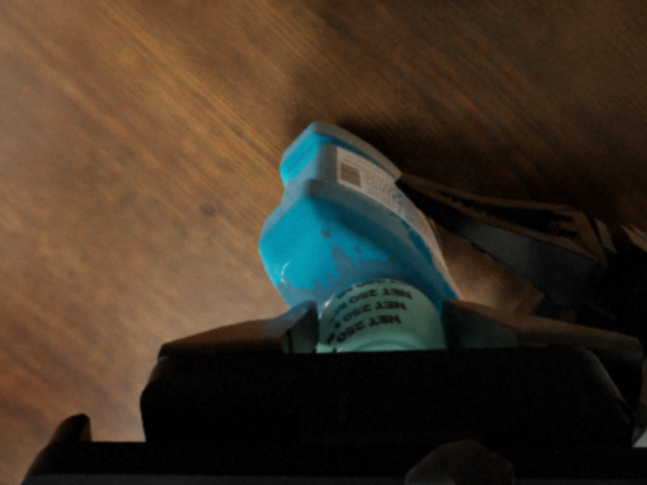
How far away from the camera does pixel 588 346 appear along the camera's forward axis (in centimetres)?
11.4

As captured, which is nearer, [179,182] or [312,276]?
[312,276]

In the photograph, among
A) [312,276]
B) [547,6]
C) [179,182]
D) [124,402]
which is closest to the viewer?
[312,276]

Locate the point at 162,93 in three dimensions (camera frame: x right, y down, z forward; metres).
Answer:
(-0.069, -0.064, 0.322)

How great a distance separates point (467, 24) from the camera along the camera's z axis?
303mm

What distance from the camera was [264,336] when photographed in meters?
0.12

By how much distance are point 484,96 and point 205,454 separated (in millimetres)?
251

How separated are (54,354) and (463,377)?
0.31m

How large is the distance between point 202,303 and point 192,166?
0.07 meters

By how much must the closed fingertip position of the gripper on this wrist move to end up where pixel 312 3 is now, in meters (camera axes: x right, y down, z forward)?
(-0.019, -0.120, 0.111)

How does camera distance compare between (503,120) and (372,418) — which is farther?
(503,120)

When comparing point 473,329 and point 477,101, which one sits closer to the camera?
point 473,329

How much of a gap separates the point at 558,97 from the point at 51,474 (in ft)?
0.89

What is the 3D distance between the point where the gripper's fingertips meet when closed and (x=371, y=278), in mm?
12

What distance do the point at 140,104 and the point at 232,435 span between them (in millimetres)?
239

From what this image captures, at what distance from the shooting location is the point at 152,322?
0.36m

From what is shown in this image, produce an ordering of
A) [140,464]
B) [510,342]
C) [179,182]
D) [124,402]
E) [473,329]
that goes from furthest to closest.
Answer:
[124,402] → [179,182] → [473,329] → [510,342] → [140,464]

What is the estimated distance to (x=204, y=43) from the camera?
0.31 m

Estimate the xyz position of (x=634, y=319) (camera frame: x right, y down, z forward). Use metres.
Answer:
(0.106, 0.026, 0.248)

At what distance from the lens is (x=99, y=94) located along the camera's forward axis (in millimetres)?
324

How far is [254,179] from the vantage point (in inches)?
13.10

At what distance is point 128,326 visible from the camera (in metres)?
0.36

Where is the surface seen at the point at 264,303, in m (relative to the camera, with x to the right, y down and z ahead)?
(-0.028, 0.029, 0.355)

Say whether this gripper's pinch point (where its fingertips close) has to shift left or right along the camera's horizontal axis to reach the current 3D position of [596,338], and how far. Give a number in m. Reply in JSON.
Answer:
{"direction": "right", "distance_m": 0.029}

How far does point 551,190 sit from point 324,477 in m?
0.26

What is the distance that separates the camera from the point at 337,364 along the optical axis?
0.11 m

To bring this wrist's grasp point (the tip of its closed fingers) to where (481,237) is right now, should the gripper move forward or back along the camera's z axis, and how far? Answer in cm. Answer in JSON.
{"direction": "forward", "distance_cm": 6.2}
